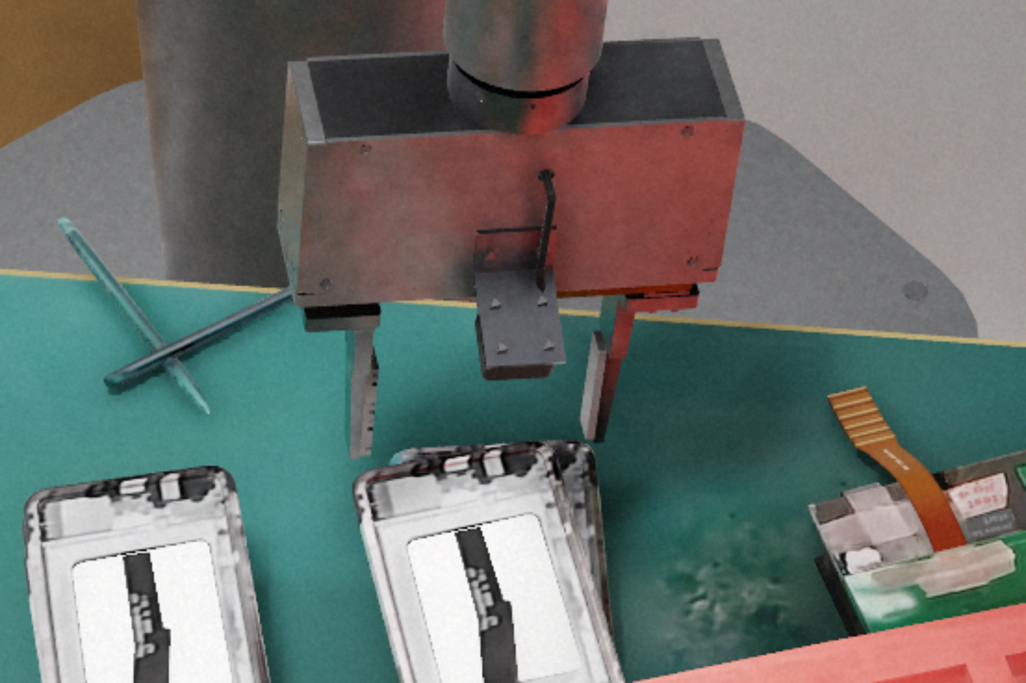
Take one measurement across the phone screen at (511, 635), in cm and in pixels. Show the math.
True size ≈ 7.7 cm
Edge pixels: (395, 666), (602, 612)
Size in pixels = √((602 − 395)² + (666 − 612)²) = 214 px
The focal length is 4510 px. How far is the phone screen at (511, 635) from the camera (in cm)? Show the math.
Distance from the camera = focal length × true size ÷ size in pixels = 4510 × 7.7 ÷ 214 = 162.3 cm
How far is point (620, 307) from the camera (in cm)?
155.1
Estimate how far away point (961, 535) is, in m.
1.610
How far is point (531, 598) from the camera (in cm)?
160.4
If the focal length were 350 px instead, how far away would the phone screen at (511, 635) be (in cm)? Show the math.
Distance from the camera = focal length × true size ÷ size in pixels = 350 × 7.7 ÷ 214 = 12.6 cm
